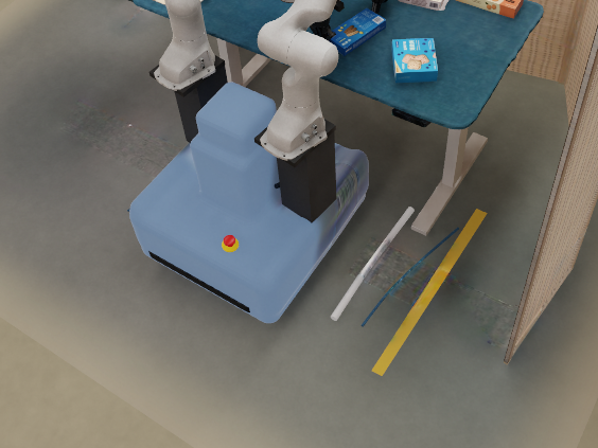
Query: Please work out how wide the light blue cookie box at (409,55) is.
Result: 15 centimeters.
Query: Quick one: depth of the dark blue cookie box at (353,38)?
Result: 279 centimeters.
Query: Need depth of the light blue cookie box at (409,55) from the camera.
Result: 270 centimeters.
